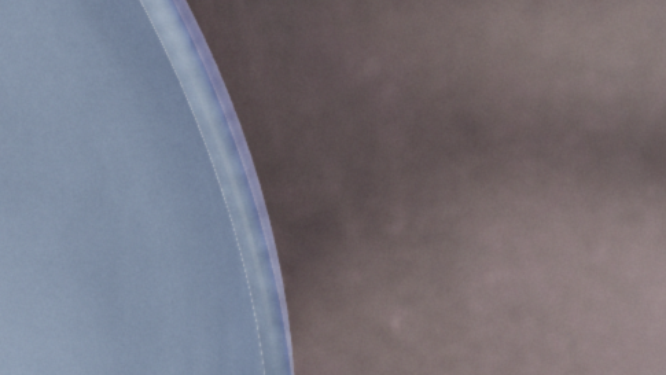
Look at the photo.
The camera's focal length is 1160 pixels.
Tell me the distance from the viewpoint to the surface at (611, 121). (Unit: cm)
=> 18.5 cm
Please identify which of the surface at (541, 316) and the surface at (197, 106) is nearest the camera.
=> the surface at (197, 106)
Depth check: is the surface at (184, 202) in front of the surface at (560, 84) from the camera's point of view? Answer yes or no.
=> yes
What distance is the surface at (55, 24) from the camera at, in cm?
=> 15.2 cm
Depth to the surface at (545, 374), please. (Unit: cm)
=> 20.4 cm
